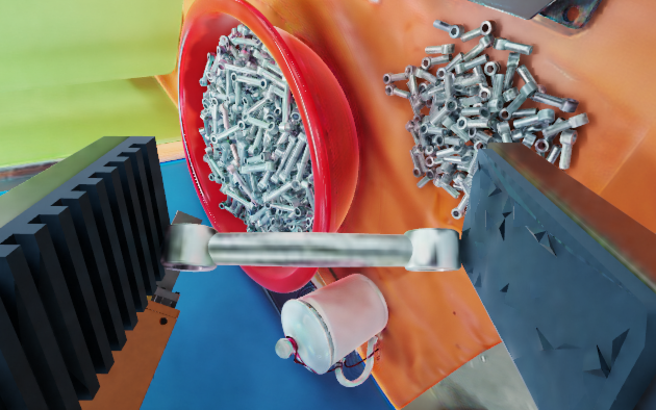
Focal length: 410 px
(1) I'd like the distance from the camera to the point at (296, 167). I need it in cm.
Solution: about 40.4 centimeters
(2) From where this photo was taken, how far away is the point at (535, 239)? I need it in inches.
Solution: about 2.0 inches
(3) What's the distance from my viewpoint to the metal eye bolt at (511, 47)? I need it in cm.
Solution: about 29.0 centimeters
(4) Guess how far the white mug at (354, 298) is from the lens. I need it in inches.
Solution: about 19.0 inches
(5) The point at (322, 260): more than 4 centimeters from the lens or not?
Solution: yes
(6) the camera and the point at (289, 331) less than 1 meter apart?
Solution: yes
